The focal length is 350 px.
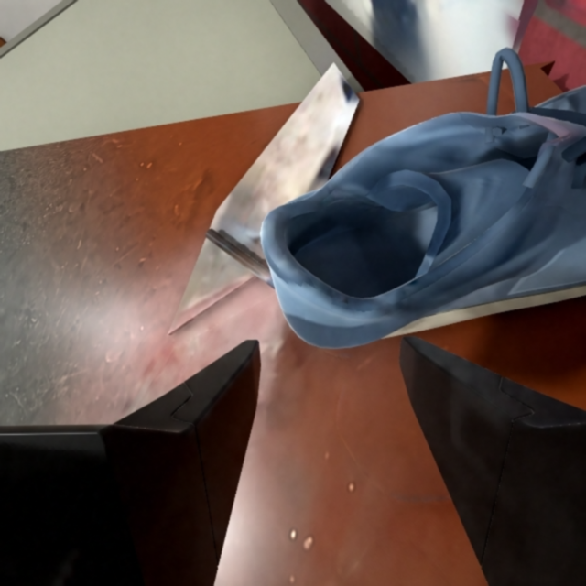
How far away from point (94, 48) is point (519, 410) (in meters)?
0.678

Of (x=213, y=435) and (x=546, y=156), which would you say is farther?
(x=546, y=156)

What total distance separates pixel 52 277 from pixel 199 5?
405mm

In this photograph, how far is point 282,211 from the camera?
153 mm

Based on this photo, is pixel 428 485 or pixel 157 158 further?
pixel 157 158

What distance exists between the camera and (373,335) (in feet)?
0.600

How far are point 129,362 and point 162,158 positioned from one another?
0.205 meters

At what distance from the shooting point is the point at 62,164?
1.298ft

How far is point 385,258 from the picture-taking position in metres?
0.213

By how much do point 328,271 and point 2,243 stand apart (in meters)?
0.385

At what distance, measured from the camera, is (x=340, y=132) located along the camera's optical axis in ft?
0.965

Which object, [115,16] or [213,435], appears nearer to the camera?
[213,435]

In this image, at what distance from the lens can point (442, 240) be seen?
158mm

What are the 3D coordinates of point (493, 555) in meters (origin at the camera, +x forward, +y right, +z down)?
(0.067, 0.039, 0.051)

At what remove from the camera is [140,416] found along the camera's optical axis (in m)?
0.064

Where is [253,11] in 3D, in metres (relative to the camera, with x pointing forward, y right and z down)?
(0.423, -0.049, -0.345)

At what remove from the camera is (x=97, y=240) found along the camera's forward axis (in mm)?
343
